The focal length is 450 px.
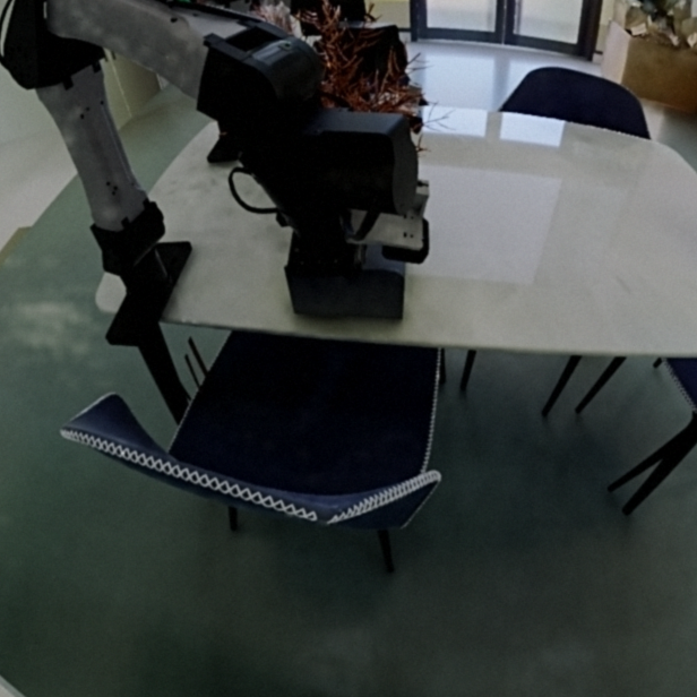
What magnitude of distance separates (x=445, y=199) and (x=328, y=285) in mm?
313

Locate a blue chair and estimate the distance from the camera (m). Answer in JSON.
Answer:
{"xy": [309, 401], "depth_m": 0.845}

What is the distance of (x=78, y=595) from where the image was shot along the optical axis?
0.977 m

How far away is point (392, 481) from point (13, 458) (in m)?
1.350

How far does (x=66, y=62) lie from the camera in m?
0.312

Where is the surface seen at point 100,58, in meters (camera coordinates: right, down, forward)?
(-0.243, -0.291, 0.338)

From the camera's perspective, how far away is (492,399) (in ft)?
4.229

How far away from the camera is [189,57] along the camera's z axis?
252 mm

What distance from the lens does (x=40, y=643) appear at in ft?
2.881

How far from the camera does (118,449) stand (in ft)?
1.180

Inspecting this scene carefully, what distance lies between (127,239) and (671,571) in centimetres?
143.3

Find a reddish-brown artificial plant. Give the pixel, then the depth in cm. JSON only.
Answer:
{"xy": [338, 93], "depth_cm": 42.8}

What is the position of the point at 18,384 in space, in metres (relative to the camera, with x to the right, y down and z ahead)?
(-1.280, 0.138, 1.433)

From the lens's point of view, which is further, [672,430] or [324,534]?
[672,430]

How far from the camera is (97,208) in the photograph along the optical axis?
0.453 meters

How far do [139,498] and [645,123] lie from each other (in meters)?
1.702

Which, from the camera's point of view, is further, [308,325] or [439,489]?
[439,489]

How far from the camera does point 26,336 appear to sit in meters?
1.581

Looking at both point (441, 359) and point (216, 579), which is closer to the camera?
point (216, 579)
